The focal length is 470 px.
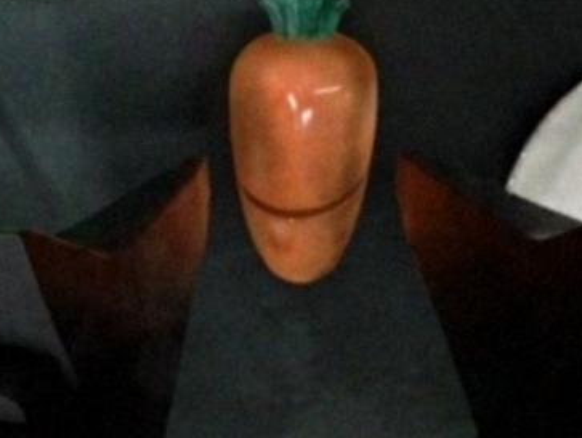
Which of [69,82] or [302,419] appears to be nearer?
[69,82]

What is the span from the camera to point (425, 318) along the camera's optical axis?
175mm

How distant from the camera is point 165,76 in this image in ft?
0.396

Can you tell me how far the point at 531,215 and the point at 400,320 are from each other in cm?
11.3

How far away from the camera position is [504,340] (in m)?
0.069

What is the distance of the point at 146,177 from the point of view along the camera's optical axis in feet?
0.450

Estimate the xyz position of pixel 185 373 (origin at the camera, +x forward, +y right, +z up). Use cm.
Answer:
(18.7, -4.4, -6.5)

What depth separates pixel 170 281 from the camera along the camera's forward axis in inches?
3.17

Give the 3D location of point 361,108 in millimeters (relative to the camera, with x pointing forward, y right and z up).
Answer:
(96, 15, 23)

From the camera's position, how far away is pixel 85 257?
0.162 feet

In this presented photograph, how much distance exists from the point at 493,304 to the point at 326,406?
151mm

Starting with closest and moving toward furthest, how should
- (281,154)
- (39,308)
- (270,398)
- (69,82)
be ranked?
1. (39,308)
2. (281,154)
3. (69,82)
4. (270,398)

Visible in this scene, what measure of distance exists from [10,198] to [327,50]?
116 mm

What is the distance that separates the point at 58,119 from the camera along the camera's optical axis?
0.412 ft

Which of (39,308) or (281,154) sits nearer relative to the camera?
(39,308)

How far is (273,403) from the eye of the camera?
0.200 metres

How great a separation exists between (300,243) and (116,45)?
72mm

